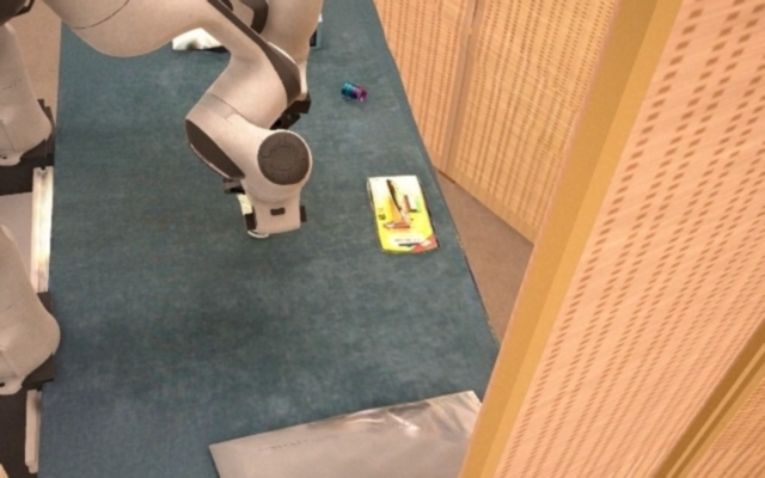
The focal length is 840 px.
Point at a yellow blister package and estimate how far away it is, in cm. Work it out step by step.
Pixel: (393, 213)
Edge pixels: (374, 219), (430, 208)
Span in the image = √((430 - 374)² + (219 - 208)²) = 57 px
Physical span ≈ 11.1 cm
Depth = focal length · physical span / span in the image = 840 · 11.1 / 57 = 163.6 cm
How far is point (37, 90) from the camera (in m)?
2.83
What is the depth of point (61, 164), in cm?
155.6
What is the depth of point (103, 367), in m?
1.27
